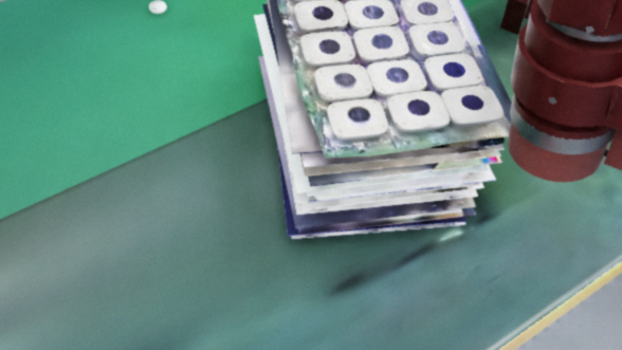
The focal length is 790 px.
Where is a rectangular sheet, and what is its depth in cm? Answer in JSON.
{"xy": [388, 74], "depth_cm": 64.5}
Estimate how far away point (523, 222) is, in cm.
75.1
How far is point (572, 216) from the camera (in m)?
0.760
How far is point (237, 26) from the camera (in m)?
0.901
